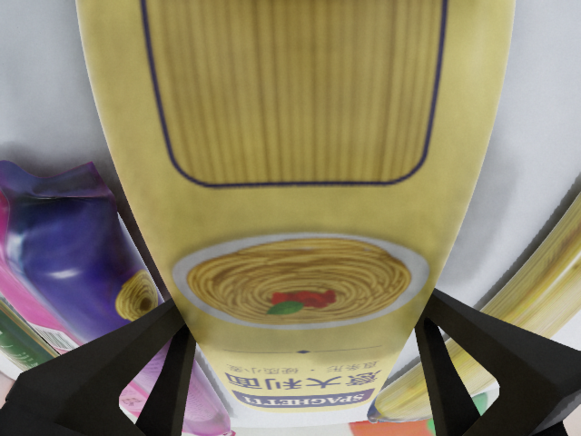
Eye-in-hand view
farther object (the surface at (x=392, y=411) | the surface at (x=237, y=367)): the surface at (x=392, y=411)
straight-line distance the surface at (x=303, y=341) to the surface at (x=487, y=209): 0.082 m
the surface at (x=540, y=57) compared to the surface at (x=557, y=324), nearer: the surface at (x=540, y=57)
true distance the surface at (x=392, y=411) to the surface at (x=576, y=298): 0.144 m
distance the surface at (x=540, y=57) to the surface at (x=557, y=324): 0.138 m
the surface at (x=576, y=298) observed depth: 0.097 m
